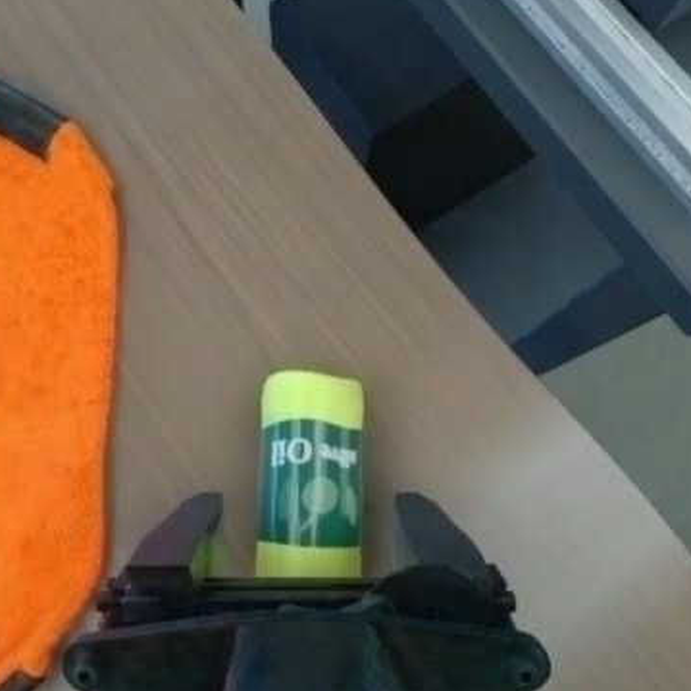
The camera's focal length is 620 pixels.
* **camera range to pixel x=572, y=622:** 0.212 meters.
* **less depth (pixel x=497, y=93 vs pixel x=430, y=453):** Pixel x=430, y=453.
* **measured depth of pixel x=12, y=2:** 0.255 meters.
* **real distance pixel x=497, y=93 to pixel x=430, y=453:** 0.150 meters.
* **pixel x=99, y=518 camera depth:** 0.206 meters.
